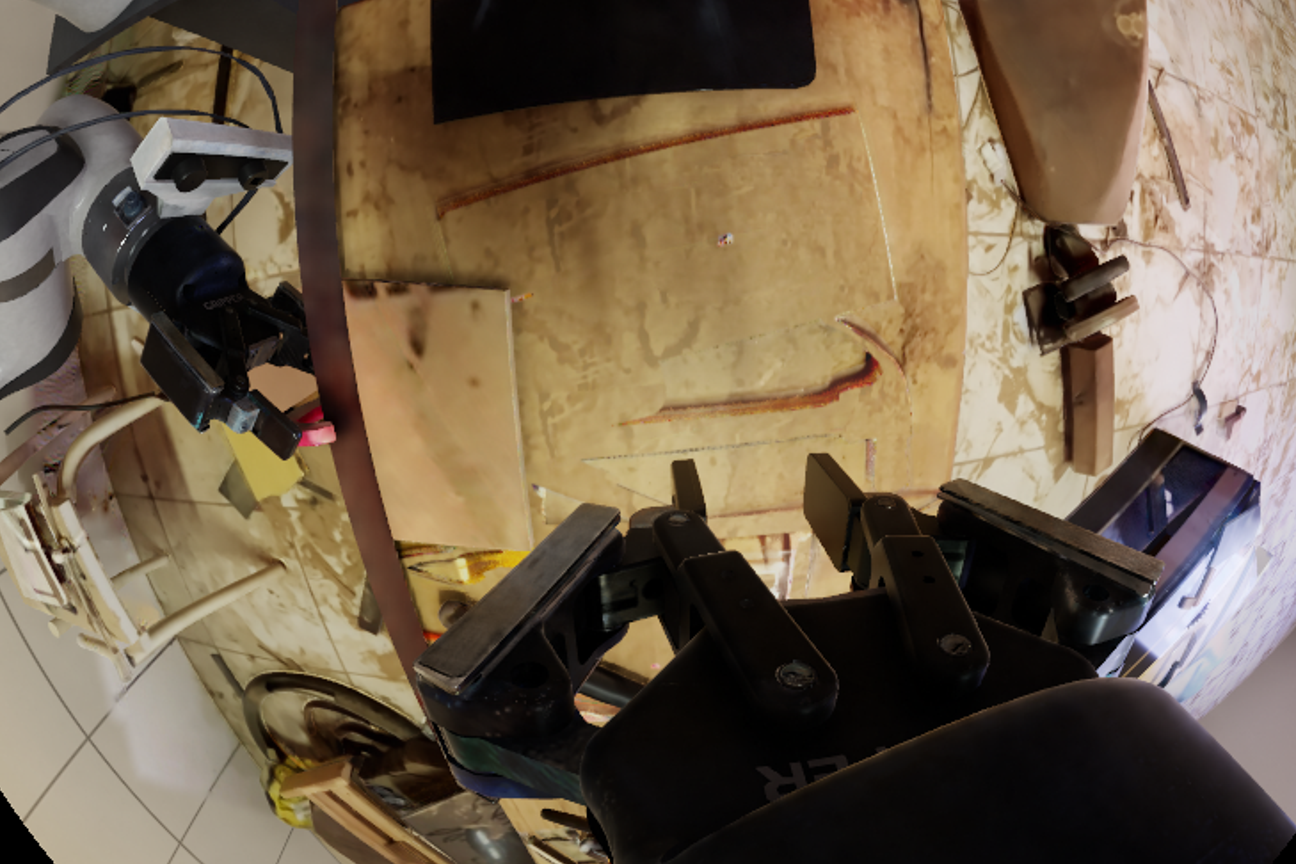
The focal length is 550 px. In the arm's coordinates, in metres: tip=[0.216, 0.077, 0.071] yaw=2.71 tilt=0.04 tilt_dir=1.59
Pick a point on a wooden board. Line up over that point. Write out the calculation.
Wooden board: at (424, 383)
Going straight down, the gripper lands at: (702, 383)
Offset right in the picture ≈ -0.143 m
Offset up in the picture ≈ 0.007 m
Picture right, in the arm's axes = (cos(yaw), sin(yaw)) = (cos(2.71), sin(2.71)) = (-0.908, 0.418)
Picture up, in the arm's axes = (-sin(yaw), cos(yaw)) = (-0.418, -0.908)
Move = offset right * picture right + offset up * picture up = -0.143 * (-0.908, 0.418) + 0.007 * (-0.418, -0.908) = (0.127, -0.066) m
New position = tip + move = (0.216, 0.077) + (0.127, -0.066) = (0.343, 0.011) m
Length of the move = sqrt(0.127^2 + (-0.066)^2) = 0.143 m
Lined up before moving (within 0.02 m)? 0.143 >= 0.02, so no
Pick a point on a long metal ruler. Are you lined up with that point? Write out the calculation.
Long metal ruler: at (315, 80)
Going straight down, the gripper lands at: (702, 383)
Offset right in the picture ≈ -0.199 m
Offset up in the picture ≈ 0.170 m
Picture right, in the arm's axes = (cos(yaw), sin(yaw)) = (cos(2.71), sin(2.71)) = (-0.908, 0.418)
Picture up, in the arm's axes = (-sin(yaw), cos(yaw)) = (-0.418, -0.908)
Move = offset right * picture right + offset up * picture up = -0.199 * (-0.908, 0.418) + 0.170 * (-0.418, -0.908) = (0.110, -0.238) m
New position = tip + move = (0.216, 0.077) + (0.110, -0.238) = (0.326, -0.161) m
Length of the move = sqrt(0.110^2 + (-0.238)^2) = 0.262 m
Lined up (within 0.02 m)? 0.262 >= 0.02, so no
